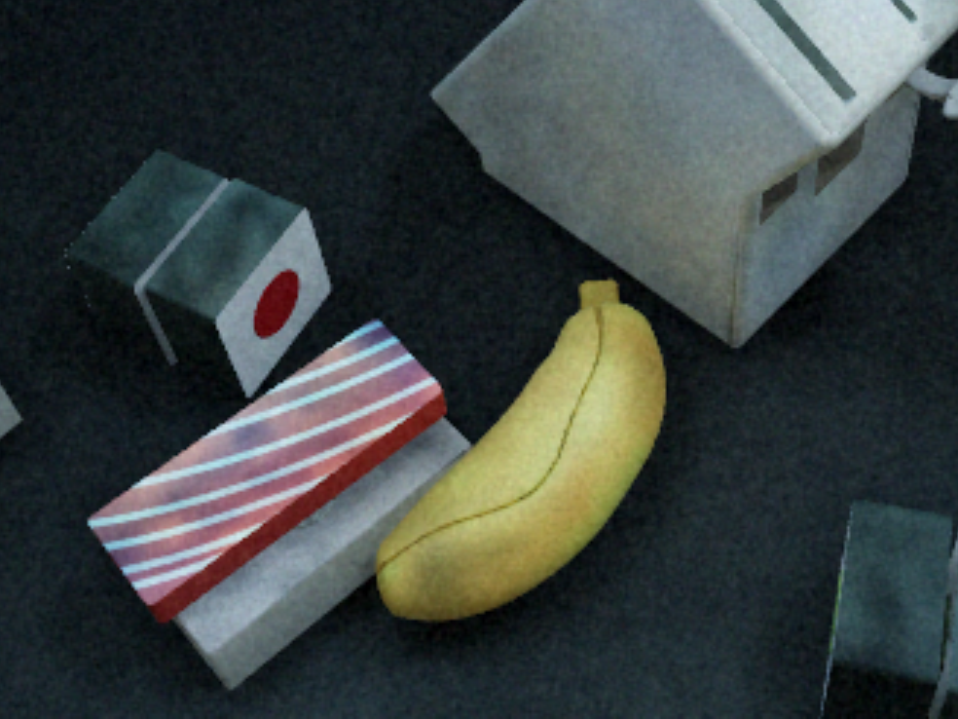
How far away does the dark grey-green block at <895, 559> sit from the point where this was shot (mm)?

approx. 332 mm

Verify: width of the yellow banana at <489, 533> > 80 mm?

nope

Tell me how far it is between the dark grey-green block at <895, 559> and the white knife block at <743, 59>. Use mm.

approx. 108 mm

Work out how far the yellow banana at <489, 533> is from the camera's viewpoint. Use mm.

approx. 344 mm

